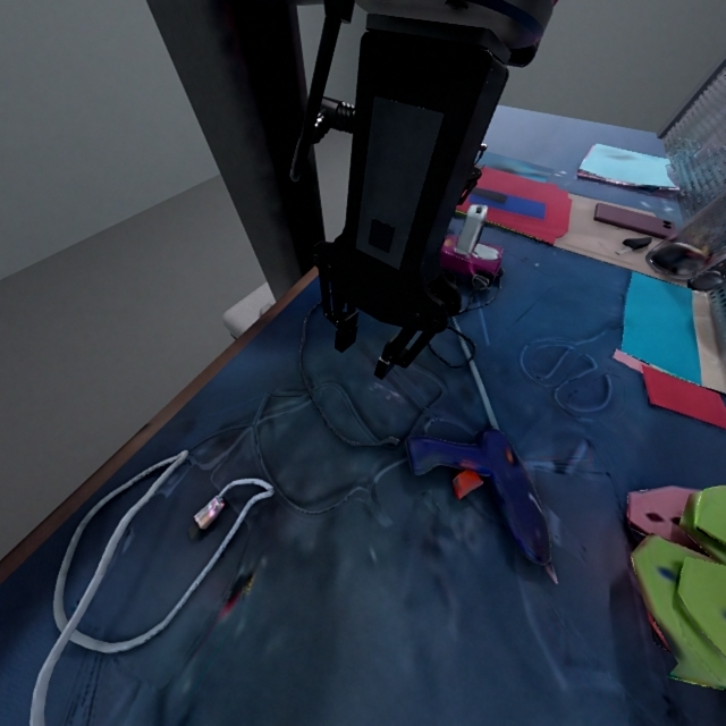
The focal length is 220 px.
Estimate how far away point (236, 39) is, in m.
0.318
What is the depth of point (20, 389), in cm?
103.7
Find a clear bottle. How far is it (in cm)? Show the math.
Pixel: (708, 244)
Edges: (683, 223), (715, 264)
Apparent size = sqrt((715 - 683)^2 + (264 - 223)^2) = 52 px
True size ≈ 8.0 cm
Distance = focal length * true size / apparent size = 220 * 8.0 / 52 = 33.8 cm
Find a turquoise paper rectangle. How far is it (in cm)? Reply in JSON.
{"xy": [655, 304], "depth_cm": 35.8}
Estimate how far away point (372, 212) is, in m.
0.097
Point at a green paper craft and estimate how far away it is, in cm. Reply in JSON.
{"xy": [697, 667], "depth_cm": 14.0}
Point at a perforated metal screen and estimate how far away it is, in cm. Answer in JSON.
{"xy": [698, 150], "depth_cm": 55.6}
